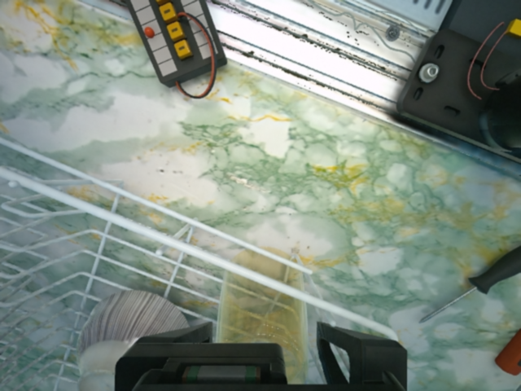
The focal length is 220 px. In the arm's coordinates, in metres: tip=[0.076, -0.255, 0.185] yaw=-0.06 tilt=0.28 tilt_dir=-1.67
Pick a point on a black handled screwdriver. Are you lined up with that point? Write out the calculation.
Black handled screwdriver: at (479, 283)
Where the gripper would land: (263, 268)
Error right in the image ~ 0.237 m
Error up in the image ~ -0.008 m
Image right, in the arm's axes = (cos(yaw), sin(yaw)) = (cos(-0.06), sin(-0.06)) = (0.998, -0.060)
Image up, in the arm's axes = (-sin(yaw), cos(yaw)) = (0.060, 0.998)
Move = error right * image right + error up * image up = 0.237 * (0.998, -0.060) + (-0.008) * (0.060, 0.998) = (0.236, -0.022) m
Goal = tip + move = (0.076, -0.255) + (0.236, -0.022) = (0.312, -0.277) m
Length of the move = sqrt(0.236**2 + (-0.022)**2) = 0.237 m
Lined up (within 0.02 m)? 0.237 >= 0.02, so no
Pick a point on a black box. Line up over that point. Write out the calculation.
Black box: at (173, 56)
Where the gripper would land: (263, 268)
Error right in the image ~ -0.079 m
Error up in the image ~ 0.216 m
Image right, in the arm's axes = (cos(yaw), sin(yaw)) = (cos(-0.06), sin(-0.06)) = (0.998, -0.060)
Image up, in the arm's axes = (-sin(yaw), cos(yaw)) = (0.060, 0.998)
Move = error right * image right + error up * image up = -0.079 * (0.998, -0.060) + 0.216 * (0.060, 0.998) = (-0.066, 0.220) m
Goal = tip + move = (0.076, -0.255) + (-0.066, 0.220) = (0.010, -0.035) m
Length of the move = sqrt((-0.066)**2 + 0.220**2) = 0.230 m
Lined up already (within 0.02 m)? 0.230 >= 0.02, so no
